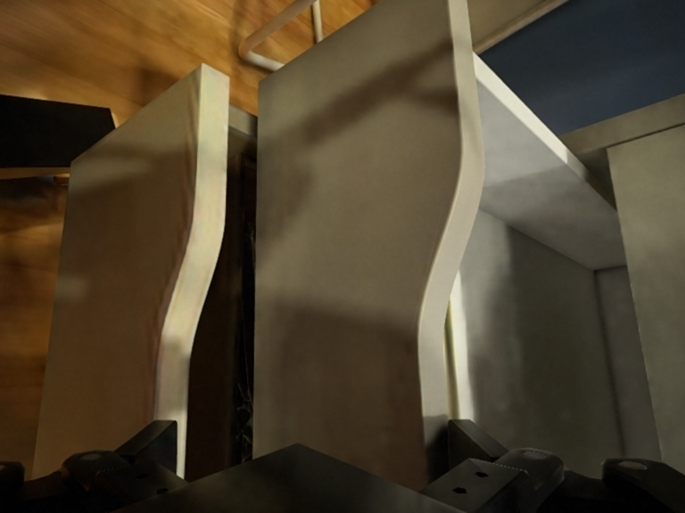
Query: How far from the camera would you say the point at (119,413) is?
Result: ~8.2 inches
Query: What is the distance between the camera and the point at (476,503)?
Result: ~3.0 inches
Query: hey which is further back, the point at (232,280) or the point at (667,112)
Result: The point at (667,112)
Query: How far does the camera sit from the point at (37,198)?
Result: ~23.1 inches
Query: Quick one: depth of the point at (623,199)?
Result: ~12.2 inches
